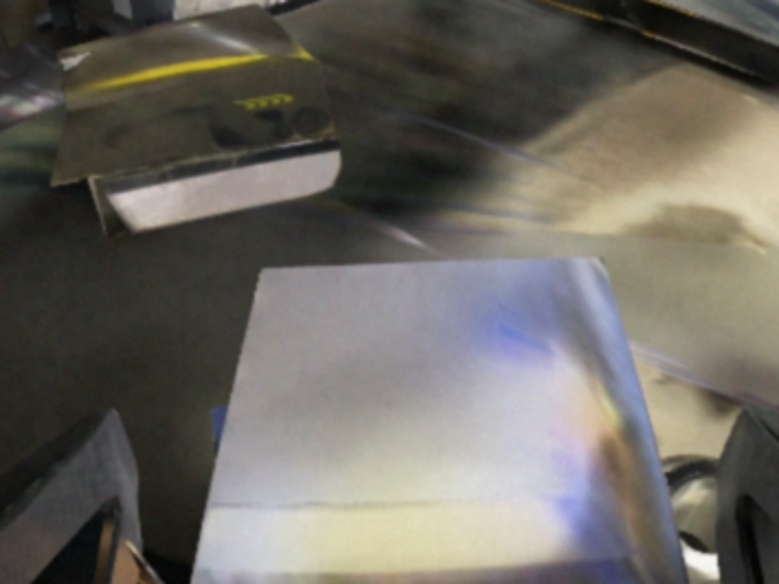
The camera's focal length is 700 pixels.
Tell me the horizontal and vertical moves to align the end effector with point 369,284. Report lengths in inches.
left: 0.4; up: 0.1
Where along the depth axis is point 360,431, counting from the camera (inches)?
3.9
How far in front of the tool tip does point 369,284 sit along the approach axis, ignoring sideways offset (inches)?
1.6
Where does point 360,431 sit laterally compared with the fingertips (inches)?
left: 0.4
